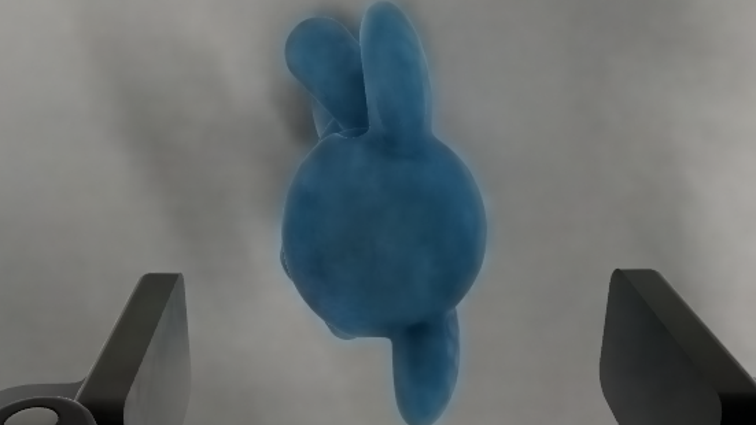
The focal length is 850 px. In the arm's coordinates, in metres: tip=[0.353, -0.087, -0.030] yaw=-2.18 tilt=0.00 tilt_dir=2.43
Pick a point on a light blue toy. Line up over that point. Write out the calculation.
Light blue toy: pixel (417, 258)
Where the gripper would land: (392, 293)
Gap right in the image ≈ 0.004 m
Gap up in the image ≈ 0.006 m
Image right, in the arm's axes = (cos(yaw), sin(yaw)) = (cos(-2.18), sin(-2.18)) = (-0.572, -0.820)
Image up, in the arm's axes = (-sin(yaw), cos(yaw)) = (0.820, -0.572)
Move = gap right × image right + gap up × image up = 0.004 × (-0.572, -0.820) + 0.006 × (0.820, -0.572) = (0.003, -0.007) m
Target = tip + move = (0.353, -0.087) + (0.003, -0.007) = (0.356, -0.094) m
Length of the move = √(0.003² + (-0.007)²) = 0.008 m
Lined up already (within 0.02 m)? 0.008 < 0.02, so yes
